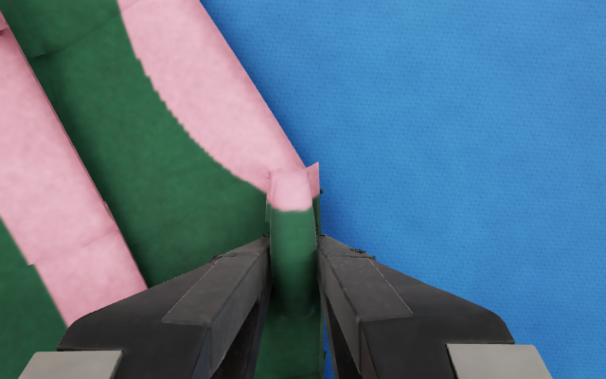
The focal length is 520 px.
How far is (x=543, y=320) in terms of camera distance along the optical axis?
0.632ft

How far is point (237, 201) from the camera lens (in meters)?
0.164

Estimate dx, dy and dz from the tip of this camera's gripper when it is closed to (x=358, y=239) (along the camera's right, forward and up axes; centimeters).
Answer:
(2.3, 2.7, -0.1)

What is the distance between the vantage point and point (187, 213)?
17.1 centimetres

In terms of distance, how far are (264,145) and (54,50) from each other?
0.075 m

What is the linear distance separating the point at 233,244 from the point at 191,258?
0.017 meters

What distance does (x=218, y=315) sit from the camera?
0.093 meters

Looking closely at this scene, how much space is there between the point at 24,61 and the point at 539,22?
166mm

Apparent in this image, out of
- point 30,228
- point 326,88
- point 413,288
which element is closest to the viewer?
point 413,288

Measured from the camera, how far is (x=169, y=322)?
0.089 meters

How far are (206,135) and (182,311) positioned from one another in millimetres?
84

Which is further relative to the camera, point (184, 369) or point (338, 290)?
point (338, 290)

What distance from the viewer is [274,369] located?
0.176 metres

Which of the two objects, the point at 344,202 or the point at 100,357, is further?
the point at 344,202

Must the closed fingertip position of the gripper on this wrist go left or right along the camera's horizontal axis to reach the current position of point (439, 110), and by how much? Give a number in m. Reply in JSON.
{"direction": "right", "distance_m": 0.051}

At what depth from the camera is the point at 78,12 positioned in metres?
0.162

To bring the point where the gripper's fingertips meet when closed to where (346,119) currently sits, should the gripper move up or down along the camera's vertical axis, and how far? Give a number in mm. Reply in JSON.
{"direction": "up", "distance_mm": 41}

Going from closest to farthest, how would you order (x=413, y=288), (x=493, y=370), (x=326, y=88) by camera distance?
(x=493, y=370) < (x=413, y=288) < (x=326, y=88)

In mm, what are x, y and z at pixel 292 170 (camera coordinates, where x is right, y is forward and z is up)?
(-3, 158, 6)

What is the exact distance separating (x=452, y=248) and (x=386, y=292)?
93mm

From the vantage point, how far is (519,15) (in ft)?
0.581

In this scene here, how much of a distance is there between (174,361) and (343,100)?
0.120 meters

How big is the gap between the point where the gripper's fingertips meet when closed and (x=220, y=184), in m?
0.031

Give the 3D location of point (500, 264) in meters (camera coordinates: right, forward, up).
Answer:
(0.072, 0.189, -0.028)

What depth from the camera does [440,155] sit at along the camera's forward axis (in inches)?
7.21

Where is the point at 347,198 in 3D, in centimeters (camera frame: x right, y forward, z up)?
(1.6, 18.5, -0.3)

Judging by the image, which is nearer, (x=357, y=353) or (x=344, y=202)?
(x=357, y=353)
